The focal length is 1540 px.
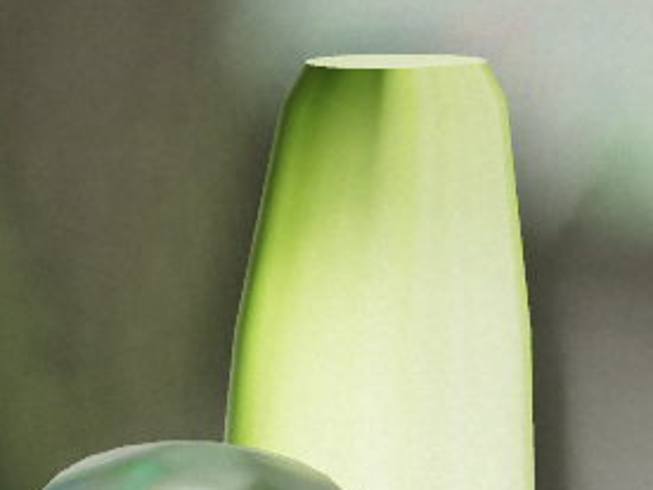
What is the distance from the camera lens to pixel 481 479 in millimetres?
147

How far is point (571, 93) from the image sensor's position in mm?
162

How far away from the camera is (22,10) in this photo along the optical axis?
155 mm

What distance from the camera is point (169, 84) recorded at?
158 millimetres

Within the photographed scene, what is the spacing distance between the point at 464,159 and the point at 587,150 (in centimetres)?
2.6

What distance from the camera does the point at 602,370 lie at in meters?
0.170

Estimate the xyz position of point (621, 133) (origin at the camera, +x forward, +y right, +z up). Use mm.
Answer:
(164, 30, 12)

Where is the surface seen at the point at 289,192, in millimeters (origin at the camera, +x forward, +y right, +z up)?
(140, -3, 5)

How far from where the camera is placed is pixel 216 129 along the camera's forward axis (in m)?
0.159

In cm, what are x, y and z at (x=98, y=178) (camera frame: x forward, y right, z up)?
(15.9, -2.4, 0.7)

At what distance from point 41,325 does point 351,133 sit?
4.5cm

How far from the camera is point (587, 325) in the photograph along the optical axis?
0.552ft

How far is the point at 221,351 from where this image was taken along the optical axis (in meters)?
0.165

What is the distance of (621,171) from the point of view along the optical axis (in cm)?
16.5
